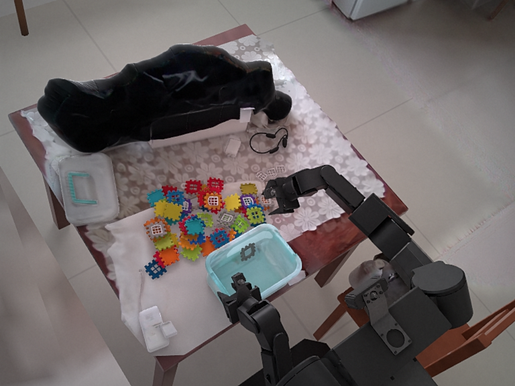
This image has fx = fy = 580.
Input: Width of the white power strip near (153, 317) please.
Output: about 0.08 m
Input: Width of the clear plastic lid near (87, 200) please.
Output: about 0.16 m
